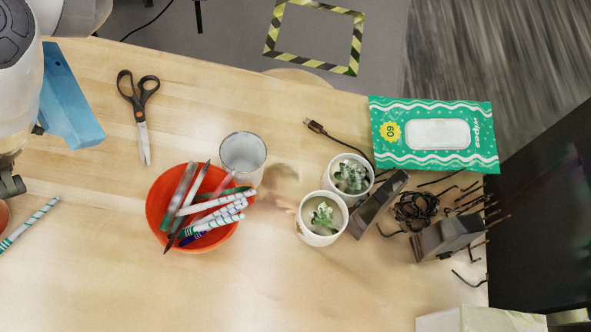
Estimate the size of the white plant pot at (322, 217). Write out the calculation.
Actual size ≈ 9.4 cm
Edge pixels: (308, 244), (334, 192)
Size in the image = √((334 − 308)² + (244 − 192)²) = 58 px
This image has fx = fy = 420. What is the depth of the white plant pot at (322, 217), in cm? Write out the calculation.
Depth = focal length × actual size / size in the image = 420 × 9.4 / 58 = 68.1 cm
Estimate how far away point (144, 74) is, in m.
0.80
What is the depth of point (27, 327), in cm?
59.3
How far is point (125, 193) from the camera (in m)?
0.70
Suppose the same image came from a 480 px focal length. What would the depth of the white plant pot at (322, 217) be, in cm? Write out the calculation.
Depth = focal length × actual size / size in the image = 480 × 9.4 / 58 = 77.8 cm
